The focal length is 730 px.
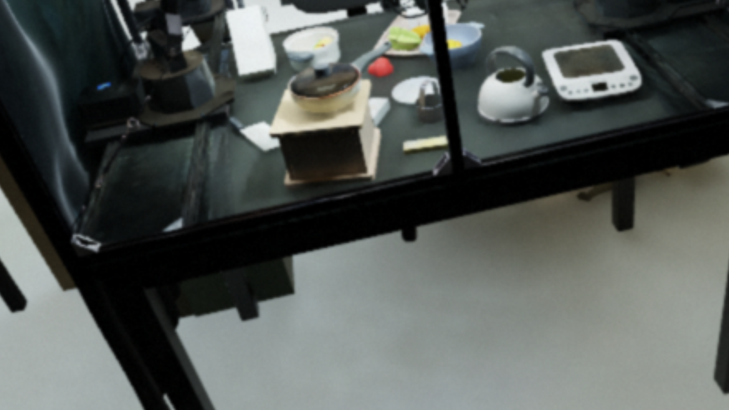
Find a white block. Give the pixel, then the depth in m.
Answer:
[250,60], 1.566 m

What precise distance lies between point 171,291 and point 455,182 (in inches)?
36.69

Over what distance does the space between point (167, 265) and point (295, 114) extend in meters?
0.318

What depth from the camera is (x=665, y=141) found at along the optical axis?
3.785ft

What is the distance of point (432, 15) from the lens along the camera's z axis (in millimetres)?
994

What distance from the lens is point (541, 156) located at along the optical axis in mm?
1158

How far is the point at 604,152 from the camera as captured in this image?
115.3 centimetres

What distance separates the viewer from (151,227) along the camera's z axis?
122.4 cm

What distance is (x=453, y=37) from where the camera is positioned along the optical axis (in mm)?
1519

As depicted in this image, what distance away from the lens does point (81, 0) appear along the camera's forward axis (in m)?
1.523

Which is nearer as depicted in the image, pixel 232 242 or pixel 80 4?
pixel 232 242

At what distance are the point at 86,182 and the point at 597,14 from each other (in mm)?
1072

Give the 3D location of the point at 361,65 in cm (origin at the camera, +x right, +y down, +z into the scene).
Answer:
(-0.4, -23.5, 122.7)

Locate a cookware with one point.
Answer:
[301, 86]

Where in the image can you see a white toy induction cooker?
[607, 61]

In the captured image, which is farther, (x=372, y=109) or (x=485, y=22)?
(x=485, y=22)

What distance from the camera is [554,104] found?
1287mm

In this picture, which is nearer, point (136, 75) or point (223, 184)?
point (223, 184)

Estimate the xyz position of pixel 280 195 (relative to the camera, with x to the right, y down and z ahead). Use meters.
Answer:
(-0.137, -0.016, 1.223)

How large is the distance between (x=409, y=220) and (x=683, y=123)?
0.479 m

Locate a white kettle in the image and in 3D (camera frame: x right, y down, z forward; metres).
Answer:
[528,100], at (0.282, -0.181, 1.232)

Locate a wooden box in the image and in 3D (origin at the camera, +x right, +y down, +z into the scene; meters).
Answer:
[321,164], at (-0.069, -0.067, 1.204)
